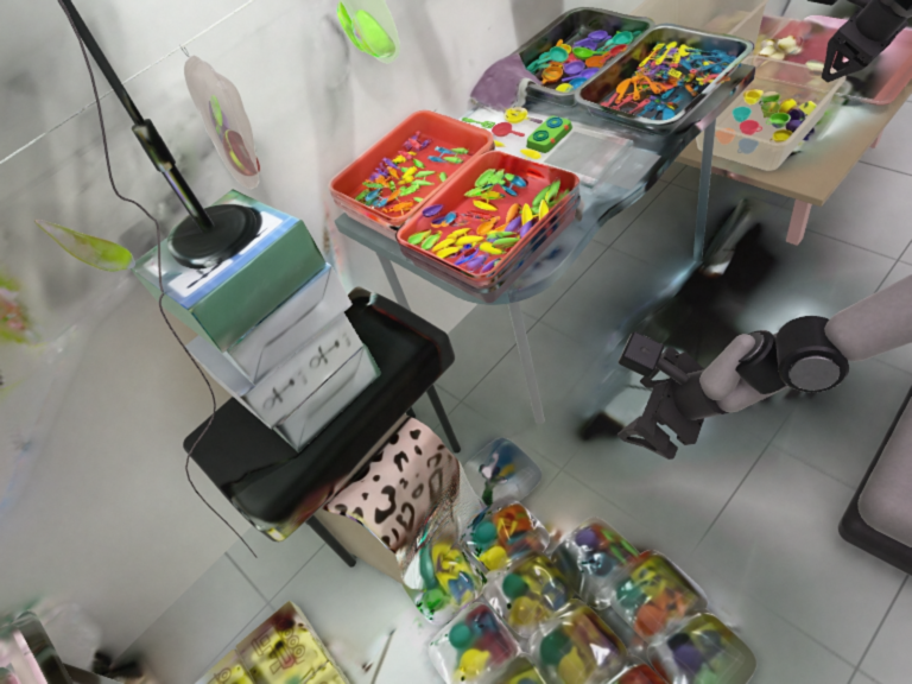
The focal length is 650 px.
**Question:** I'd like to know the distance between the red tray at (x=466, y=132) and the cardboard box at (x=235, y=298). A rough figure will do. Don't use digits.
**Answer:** twenty-three inches

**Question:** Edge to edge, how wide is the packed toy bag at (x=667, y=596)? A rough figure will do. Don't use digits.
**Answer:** five inches

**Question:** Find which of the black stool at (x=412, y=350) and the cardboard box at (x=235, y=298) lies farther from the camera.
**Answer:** the black stool

